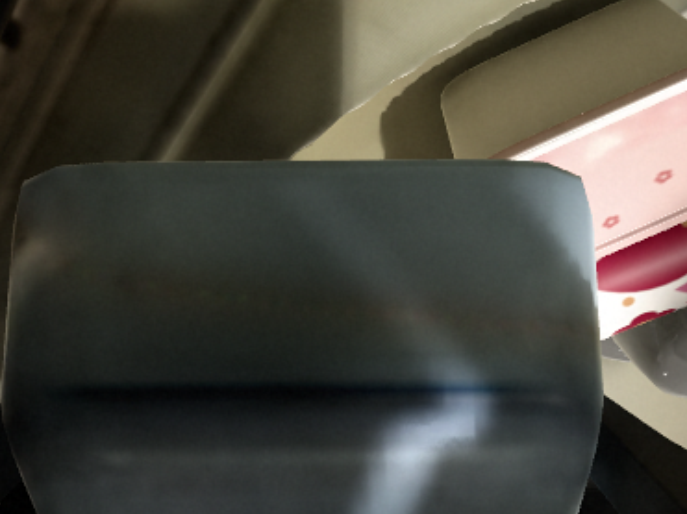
direct distance the blue lunch box at 312,472–pixel 286,61: 9.2cm
real distance pixel 582,335 to pixel 158,222: 5.5cm
measured depth of the blue lunch box at 312,472: 13.4cm
pixel 480,333 depth value: 12.7cm
nearer of pixel 295,39 and pixel 582,335: pixel 582,335
range to pixel 24,387: 12.5cm
measured distance pixel 458,490 to pixel 295,39: 9.5cm
